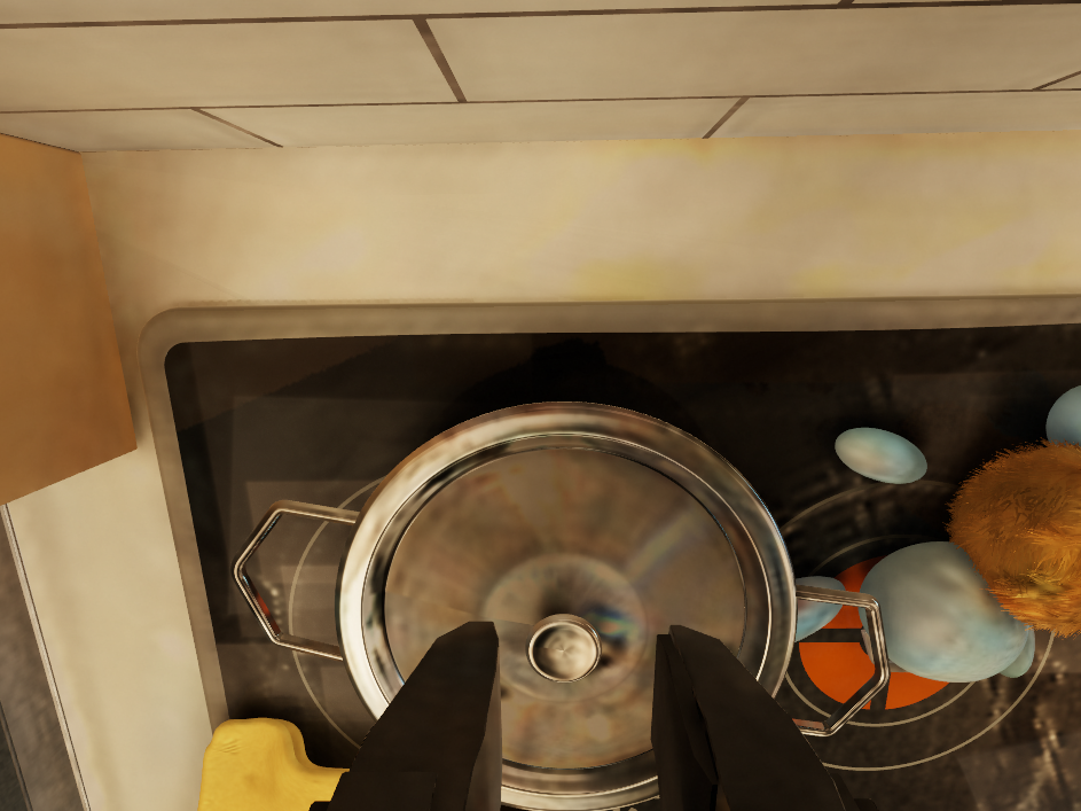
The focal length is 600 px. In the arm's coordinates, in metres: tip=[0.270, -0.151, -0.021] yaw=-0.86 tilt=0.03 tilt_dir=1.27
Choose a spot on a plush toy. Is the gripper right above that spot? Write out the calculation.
Plush toy: at (1017, 569)
Where the gripper would land: (576, 627)
Offset right in the image ≈ 0.096 m
Offset up in the image ≈ 0.009 m
Image right, in the arm's axes = (cos(yaw), sin(yaw)) = (cos(-0.86), sin(-0.86)) = (0.652, -0.758)
Image up, in the arm's axes = (-sin(yaw), cos(yaw)) = (0.758, 0.652)
Move = offset right · image right + offset up · image up = 0.096 · (0.652, -0.758) + 0.009 · (0.758, 0.652) = (0.069, -0.067) m
New position = tip + move = (0.270, -0.151) + (0.069, -0.067) = (0.339, -0.218) m
Length of the move = √(0.069² + (-0.067)²) = 0.096 m
Lined up (within 0.02 m)? 0.096 ≥ 0.02, so no
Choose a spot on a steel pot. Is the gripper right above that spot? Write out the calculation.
Steel pot: at (764, 631)
Where the gripper would land: (576, 627)
Offset right in the image ≈ 0.042 m
Offset up in the image ≈ -0.006 m
Image right, in the arm's axes = (cos(yaw), sin(yaw)) = (cos(-0.86), sin(-0.86)) = (0.652, -0.758)
Image up, in the arm's axes = (-sin(yaw), cos(yaw)) = (0.758, 0.652)
Move = offset right · image right + offset up · image up = 0.042 · (0.652, -0.758) + (-0.006) · (0.758, 0.652) = (0.023, -0.036) m
New position = tip + move = (0.270, -0.151) + (0.023, -0.036) = (0.293, -0.187) m
Length of the move = √(0.023² + (-0.036)²) = 0.043 m
Lined up (within 0.02 m)? 0.043 ≥ 0.02, so no
